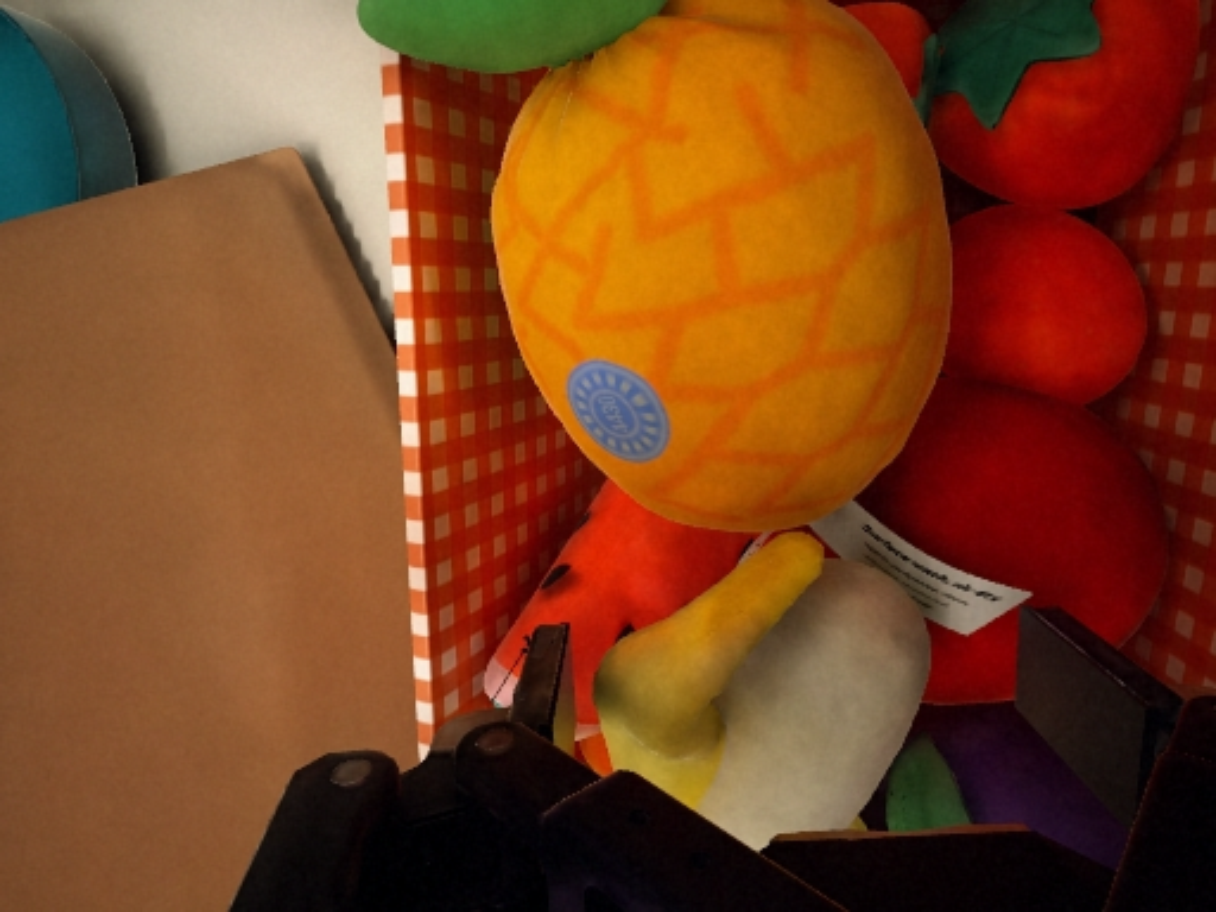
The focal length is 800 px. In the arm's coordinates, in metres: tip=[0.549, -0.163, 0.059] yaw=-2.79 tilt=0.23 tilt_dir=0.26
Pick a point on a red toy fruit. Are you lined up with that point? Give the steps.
Red toy fruit: at (1091, 326)
Spot straight below the gripper: (781, 611)
Offset right in the image ≈ 0.064 m
Offset up in the image ≈ 0.059 m
Image right, in the arm's axes = (cos(yaw), sin(yaw)) = (cos(-2.79), sin(-2.79)) = (-0.939, -0.344)
Image up, in the arm's axes = (-sin(yaw), cos(yaw)) = (0.344, -0.939)
Move = offset right × image right + offset up × image up = 0.064 × (-0.939, -0.344) + 0.059 × (0.344, -0.939) = (-0.040, -0.077) m
Target = tip + move = (0.549, -0.163) + (-0.040, -0.077) = (0.509, -0.240) m
Length of the move = √((-0.040)² + (-0.077)²) = 0.087 m
Lined up (within 0.02 m)? 0.087 ≥ 0.02, so no
